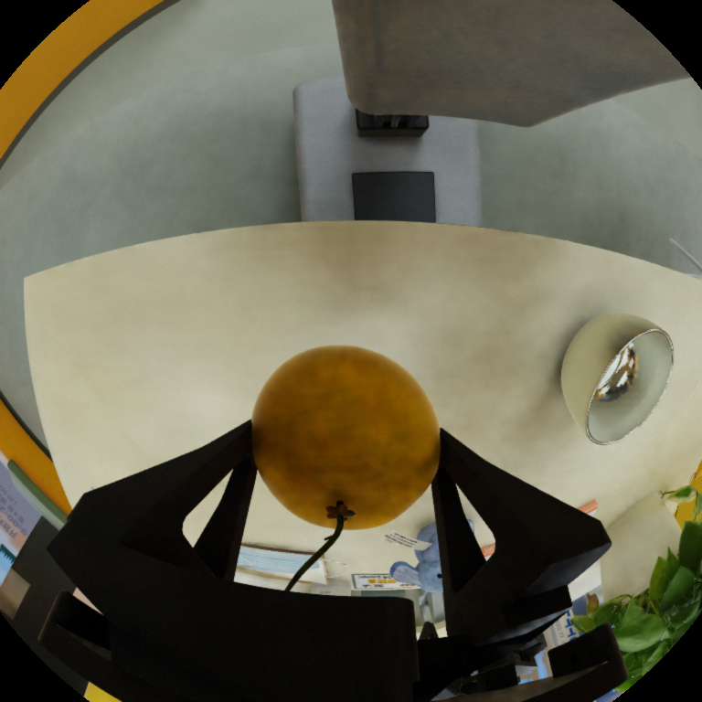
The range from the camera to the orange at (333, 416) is 9 cm.
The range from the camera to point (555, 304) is 21 cm.
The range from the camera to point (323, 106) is 56 cm.
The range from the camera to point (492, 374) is 24 cm.
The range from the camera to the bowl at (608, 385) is 22 cm.
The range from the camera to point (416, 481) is 9 cm.
